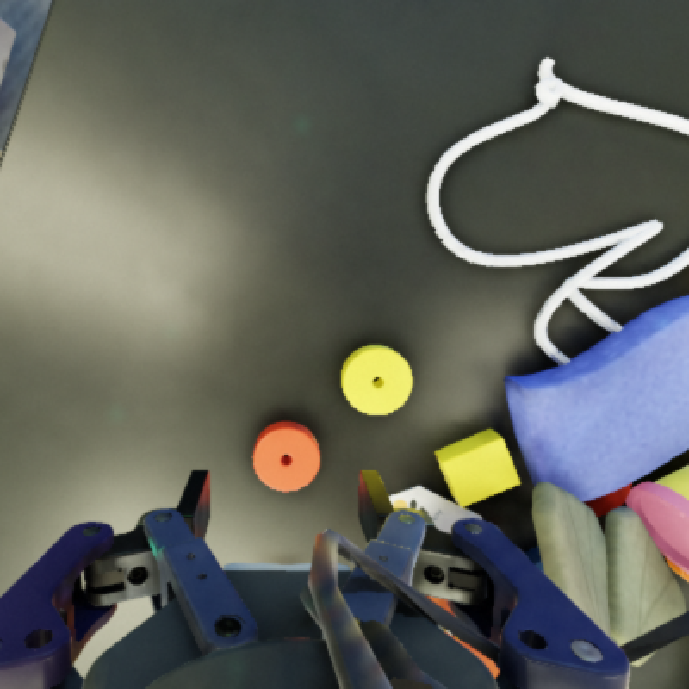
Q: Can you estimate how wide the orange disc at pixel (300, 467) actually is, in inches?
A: 1.3 inches.
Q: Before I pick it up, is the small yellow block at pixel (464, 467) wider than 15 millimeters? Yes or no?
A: Yes.
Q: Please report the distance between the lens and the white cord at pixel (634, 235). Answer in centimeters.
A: 23.5 centimeters.
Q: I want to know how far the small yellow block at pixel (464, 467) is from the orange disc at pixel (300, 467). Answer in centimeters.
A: 8.1 centimeters.
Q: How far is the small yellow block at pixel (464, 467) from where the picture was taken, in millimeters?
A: 244 millimeters.
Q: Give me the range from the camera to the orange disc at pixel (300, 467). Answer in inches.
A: 9.8 inches.
